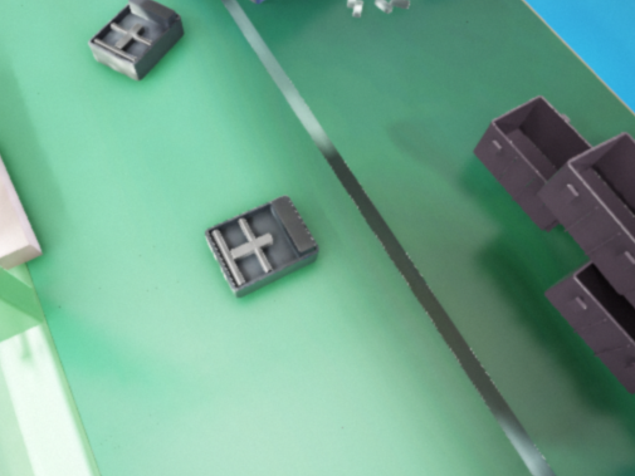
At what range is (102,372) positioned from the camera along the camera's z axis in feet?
1.36

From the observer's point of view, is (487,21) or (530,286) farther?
(487,21)

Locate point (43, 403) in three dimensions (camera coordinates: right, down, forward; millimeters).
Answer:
(-236, 143, 400)

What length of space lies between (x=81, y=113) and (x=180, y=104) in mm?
110

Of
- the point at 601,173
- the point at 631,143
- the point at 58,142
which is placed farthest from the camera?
the point at 58,142

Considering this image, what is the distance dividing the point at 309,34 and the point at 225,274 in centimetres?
35.2

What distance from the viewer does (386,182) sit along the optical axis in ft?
1.71

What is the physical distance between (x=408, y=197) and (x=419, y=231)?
0.138 ft

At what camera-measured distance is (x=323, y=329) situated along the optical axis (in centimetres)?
44.8

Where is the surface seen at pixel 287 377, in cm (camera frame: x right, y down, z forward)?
(-2.8, 12.8, 42.7)

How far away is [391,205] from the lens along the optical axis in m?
0.51

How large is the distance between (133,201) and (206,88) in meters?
0.17

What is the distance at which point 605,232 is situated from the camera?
16.13 inches

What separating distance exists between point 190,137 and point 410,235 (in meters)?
0.27

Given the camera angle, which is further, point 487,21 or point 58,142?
point 487,21

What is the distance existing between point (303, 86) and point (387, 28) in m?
0.15

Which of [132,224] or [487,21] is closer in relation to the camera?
[132,224]

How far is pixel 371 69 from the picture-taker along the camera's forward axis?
58.8 cm

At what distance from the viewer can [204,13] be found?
0.60 meters

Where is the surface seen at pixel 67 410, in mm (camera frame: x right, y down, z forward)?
(-215, 148, 399)

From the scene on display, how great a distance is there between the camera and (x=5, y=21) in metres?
0.57

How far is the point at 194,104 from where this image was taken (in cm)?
54.3

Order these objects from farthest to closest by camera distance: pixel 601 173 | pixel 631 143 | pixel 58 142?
1. pixel 58 142
2. pixel 601 173
3. pixel 631 143
